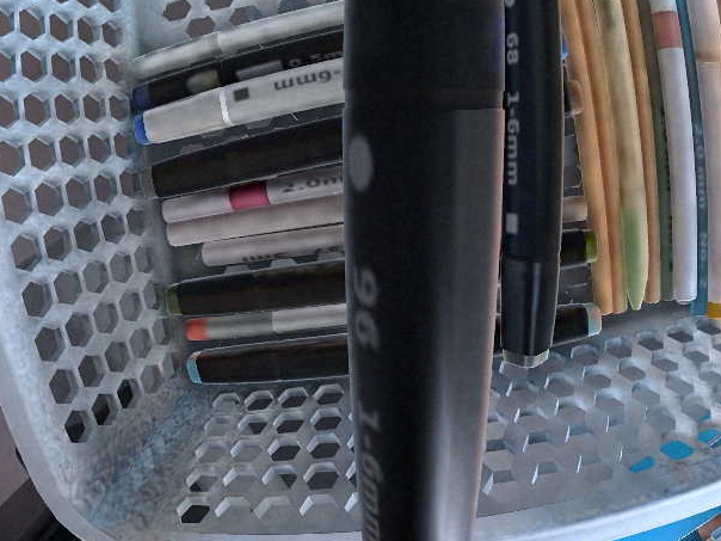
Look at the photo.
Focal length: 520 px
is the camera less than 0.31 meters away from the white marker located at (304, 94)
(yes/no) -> yes
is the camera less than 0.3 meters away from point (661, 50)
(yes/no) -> yes
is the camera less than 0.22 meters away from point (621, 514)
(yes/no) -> yes
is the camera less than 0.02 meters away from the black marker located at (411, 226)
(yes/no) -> no
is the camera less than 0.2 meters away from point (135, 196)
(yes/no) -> yes
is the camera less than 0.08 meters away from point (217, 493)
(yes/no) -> no
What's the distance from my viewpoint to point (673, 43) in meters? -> Roughly 0.141 meters from the viewpoint.
